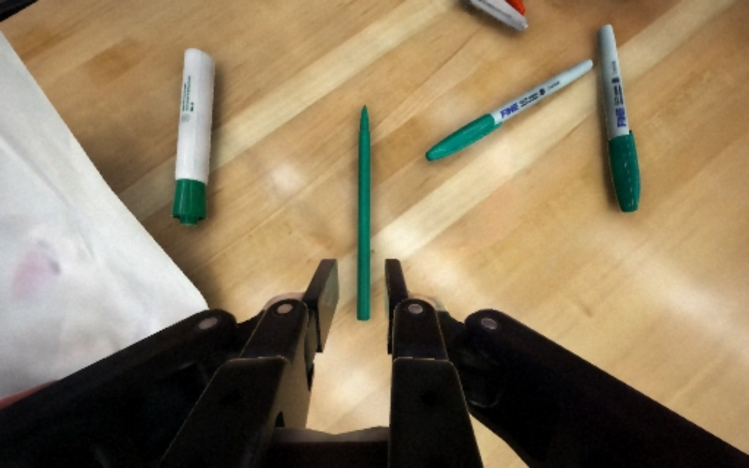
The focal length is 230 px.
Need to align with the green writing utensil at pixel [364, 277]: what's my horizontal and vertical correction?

0.1 cm right, 1.7 cm down

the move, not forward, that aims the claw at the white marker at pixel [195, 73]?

11.3 cm left, 10.9 cm up

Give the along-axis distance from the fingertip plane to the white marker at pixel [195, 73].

~8.0 cm

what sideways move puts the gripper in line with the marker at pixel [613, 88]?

17.4 cm right

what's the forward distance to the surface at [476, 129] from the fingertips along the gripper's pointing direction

~6.8 cm

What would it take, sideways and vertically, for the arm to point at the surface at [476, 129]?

7.5 cm right, 7.3 cm up

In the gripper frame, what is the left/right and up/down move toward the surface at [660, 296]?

19.6 cm right, 3.3 cm down

